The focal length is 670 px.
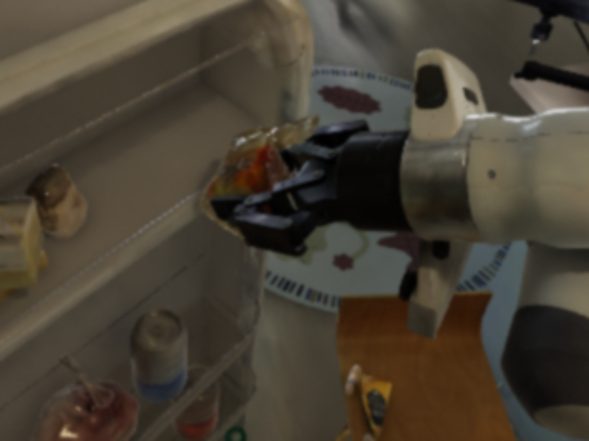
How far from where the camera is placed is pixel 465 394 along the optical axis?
1.488 metres

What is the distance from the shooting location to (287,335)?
7.345 feet

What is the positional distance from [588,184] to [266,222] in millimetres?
219

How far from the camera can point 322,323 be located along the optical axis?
2279 millimetres

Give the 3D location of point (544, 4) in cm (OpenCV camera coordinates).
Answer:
(34.9, -30.2, 87.9)

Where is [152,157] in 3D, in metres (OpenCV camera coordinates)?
(-0.127, -0.060, 0.618)

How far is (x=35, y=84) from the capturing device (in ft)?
1.471

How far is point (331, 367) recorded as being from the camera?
2175 millimetres

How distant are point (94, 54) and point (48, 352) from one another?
1.355ft

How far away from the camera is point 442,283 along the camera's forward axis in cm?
47.5

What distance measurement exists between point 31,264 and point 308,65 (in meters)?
0.283

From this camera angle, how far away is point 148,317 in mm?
827

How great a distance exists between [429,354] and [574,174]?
1.244 meters

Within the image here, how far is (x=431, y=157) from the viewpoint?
41.7 centimetres
